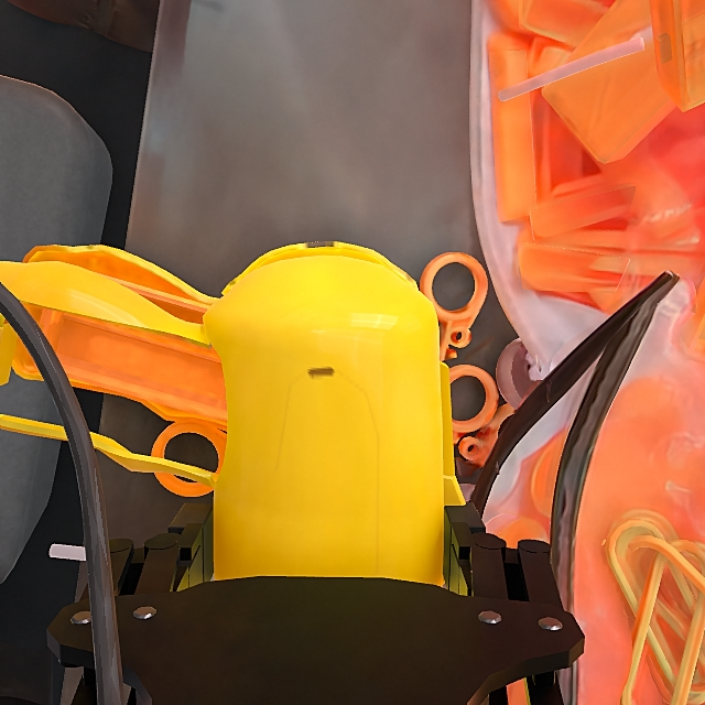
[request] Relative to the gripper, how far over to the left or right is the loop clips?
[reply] Right: 3.7 inches
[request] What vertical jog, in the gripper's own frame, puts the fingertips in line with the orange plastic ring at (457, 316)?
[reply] Up: 1.9 inches
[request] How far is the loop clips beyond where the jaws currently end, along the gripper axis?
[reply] About 0.5 inches
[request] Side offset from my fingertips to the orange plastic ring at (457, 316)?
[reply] Right: 1.7 inches
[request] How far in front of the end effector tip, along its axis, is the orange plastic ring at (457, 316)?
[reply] About 2.8 inches
